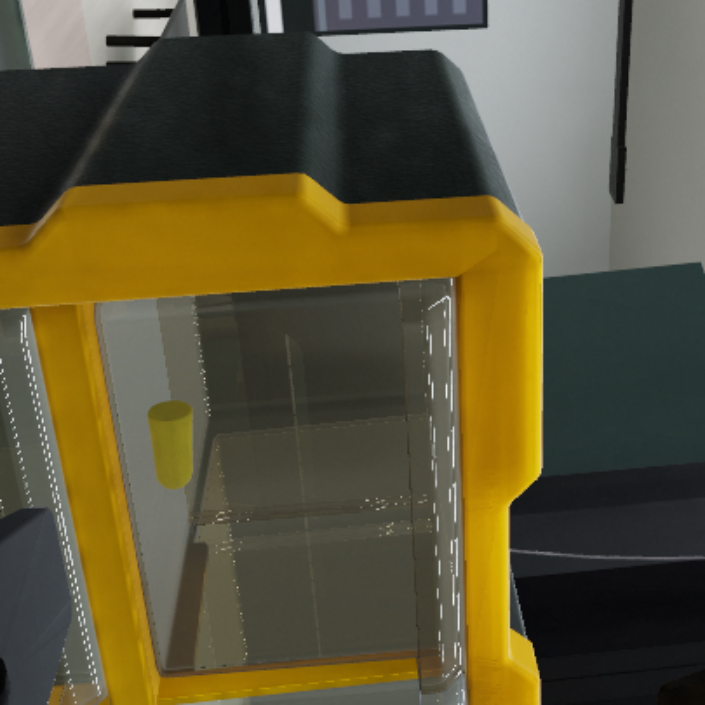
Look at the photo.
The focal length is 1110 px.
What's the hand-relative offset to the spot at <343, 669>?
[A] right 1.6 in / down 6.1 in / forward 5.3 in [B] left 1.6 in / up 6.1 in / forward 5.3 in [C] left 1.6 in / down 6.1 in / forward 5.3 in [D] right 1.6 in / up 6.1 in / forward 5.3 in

C

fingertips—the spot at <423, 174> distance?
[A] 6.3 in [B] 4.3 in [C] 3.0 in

A

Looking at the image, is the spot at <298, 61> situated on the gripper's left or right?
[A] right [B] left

B

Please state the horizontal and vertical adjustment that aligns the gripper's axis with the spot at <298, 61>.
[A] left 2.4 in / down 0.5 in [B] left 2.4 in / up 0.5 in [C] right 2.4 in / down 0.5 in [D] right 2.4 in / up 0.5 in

A

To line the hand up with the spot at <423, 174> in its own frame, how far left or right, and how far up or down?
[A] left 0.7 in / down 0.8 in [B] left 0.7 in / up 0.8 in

A

